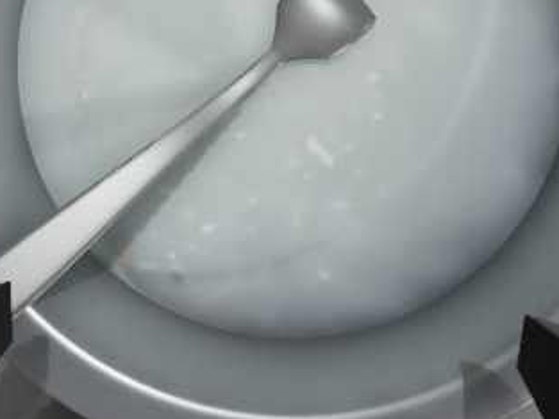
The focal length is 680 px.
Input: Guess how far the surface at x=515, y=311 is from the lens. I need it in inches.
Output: Somewhere near 6.1 inches.
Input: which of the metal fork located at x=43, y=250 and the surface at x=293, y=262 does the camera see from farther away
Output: Farther: the surface at x=293, y=262
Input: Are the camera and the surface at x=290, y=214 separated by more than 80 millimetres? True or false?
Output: true
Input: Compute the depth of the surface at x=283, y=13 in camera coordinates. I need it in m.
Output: It's 0.169 metres away.
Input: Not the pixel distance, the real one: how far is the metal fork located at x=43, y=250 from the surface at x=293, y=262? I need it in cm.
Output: Best guess: 6.2 centimetres.
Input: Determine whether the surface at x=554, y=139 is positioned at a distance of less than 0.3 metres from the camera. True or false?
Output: true
